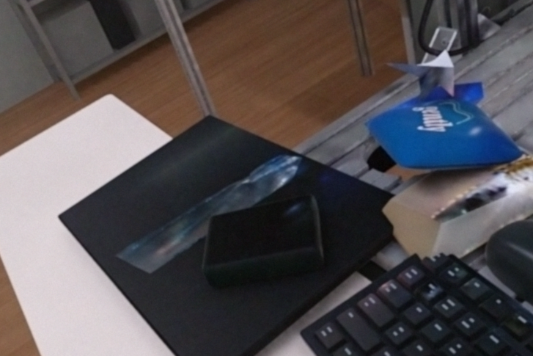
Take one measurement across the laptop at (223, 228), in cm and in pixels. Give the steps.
Real size ≈ 23.4 cm
Edges: (132, 306), (309, 157)
Size in pixels = √((309 - 132)² + (306 - 157)²) = 231 px
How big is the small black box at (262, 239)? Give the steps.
Real size ≈ 10.0 cm
Edges: (204, 251), (320, 229)
Size in pixels = √((320 - 204)² + (251 - 229)²) = 118 px
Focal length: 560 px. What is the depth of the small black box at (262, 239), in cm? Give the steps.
Depth = focal length · real size / size in pixels = 560 · 10.0 / 118 = 47.5 cm
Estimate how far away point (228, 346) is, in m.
0.423
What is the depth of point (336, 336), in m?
0.400
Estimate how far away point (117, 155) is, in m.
0.794
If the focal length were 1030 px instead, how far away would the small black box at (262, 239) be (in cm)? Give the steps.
Depth = focal length · real size / size in pixels = 1030 · 10.0 / 118 = 87.3 cm
